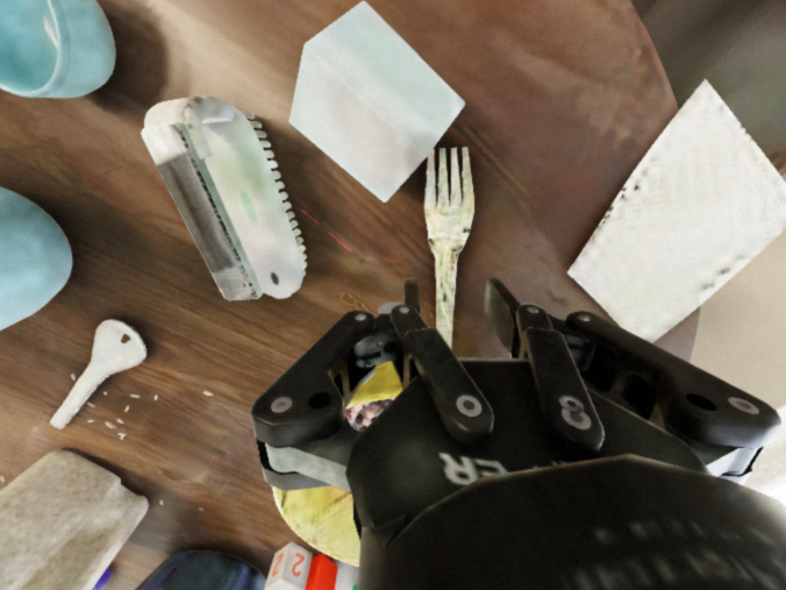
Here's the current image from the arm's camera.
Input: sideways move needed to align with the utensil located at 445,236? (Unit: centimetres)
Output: 0.2 cm to the left.
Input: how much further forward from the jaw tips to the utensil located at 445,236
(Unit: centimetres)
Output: 1.1 cm.
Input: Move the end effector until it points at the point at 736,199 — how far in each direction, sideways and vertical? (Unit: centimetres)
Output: 17.7 cm to the right / 5.0 cm up.
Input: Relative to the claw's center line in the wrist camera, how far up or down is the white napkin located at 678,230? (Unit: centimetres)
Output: 3.0 cm up.
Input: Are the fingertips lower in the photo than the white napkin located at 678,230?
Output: Yes.
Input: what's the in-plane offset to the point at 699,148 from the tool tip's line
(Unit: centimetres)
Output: 14.3 cm to the right / 7.9 cm up.
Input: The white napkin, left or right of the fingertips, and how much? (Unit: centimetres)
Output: 14.8 cm to the right.
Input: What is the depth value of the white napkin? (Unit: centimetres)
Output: 18.4 cm.
